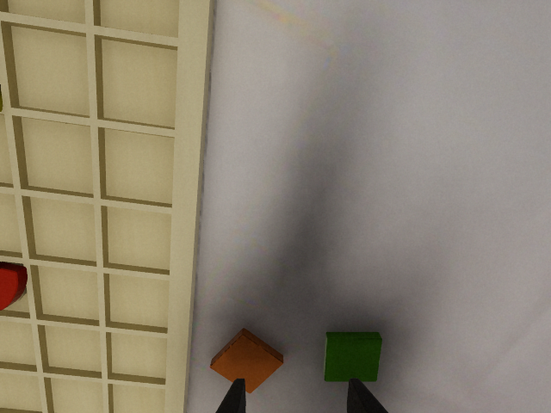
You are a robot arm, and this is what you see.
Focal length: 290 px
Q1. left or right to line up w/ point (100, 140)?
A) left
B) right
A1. A)

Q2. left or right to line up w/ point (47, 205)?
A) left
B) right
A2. A)

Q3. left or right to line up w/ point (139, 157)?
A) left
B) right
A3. A)

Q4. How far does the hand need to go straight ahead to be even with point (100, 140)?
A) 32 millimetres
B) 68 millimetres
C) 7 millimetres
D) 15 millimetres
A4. A)

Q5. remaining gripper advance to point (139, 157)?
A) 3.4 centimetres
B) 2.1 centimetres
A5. A)

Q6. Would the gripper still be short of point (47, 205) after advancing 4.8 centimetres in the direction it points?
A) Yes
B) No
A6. B)

